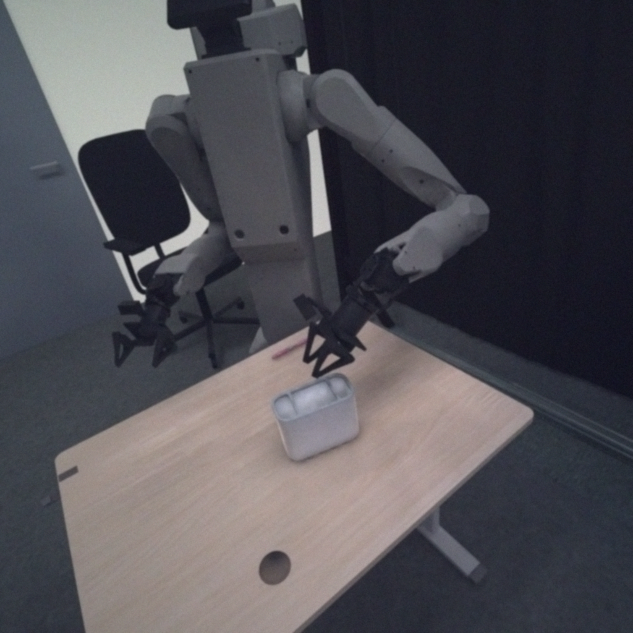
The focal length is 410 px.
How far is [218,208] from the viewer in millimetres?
1295

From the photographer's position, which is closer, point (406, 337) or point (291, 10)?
point (291, 10)

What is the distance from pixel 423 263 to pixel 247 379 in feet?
1.683

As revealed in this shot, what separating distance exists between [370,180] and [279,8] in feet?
4.091

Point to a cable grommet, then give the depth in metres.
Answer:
(277, 564), 0.612 metres

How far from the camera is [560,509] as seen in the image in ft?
4.107

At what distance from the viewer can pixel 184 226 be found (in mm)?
2305

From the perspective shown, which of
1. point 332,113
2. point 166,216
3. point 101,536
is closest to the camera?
point 101,536

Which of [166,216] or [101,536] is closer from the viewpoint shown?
[101,536]

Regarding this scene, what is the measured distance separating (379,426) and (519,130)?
1230 mm

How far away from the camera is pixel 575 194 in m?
1.375

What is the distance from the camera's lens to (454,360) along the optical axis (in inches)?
71.41

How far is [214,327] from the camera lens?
248.4 centimetres

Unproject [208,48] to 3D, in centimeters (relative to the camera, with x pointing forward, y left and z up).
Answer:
(85.7, 22.6, 56.0)

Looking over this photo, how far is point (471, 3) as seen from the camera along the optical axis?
138.9 cm

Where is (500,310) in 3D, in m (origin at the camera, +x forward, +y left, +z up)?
(1.815, -0.815, 0.029)

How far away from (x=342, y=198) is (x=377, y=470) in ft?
5.037

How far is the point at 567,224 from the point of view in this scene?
1.450 metres

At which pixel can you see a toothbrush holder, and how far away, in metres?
[309, 421], 0.724 metres
